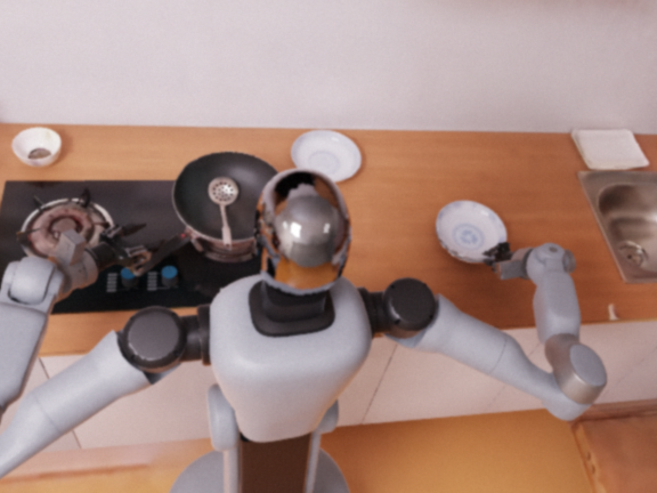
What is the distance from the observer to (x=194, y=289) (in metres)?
1.68

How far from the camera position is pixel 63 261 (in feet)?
4.24

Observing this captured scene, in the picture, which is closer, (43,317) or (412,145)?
(43,317)

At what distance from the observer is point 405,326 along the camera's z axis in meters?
1.19

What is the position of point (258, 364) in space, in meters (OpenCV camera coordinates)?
(-0.108, 0.183, 1.060)

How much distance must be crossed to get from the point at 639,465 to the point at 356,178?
151.1 centimetres

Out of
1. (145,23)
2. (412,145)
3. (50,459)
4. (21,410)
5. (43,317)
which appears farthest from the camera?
(50,459)

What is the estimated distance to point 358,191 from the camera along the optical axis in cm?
195.0

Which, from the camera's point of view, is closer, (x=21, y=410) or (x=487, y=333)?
(x=21, y=410)

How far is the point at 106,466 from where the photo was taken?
89.31 inches

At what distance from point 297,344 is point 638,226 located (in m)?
1.59

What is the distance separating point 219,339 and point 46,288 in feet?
1.22

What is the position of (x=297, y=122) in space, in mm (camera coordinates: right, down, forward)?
(-93, -372, 2047)

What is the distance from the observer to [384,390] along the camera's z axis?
2.14 m

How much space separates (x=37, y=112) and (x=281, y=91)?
0.67 m

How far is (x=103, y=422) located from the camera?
2.06 m

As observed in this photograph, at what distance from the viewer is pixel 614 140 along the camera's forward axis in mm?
2214
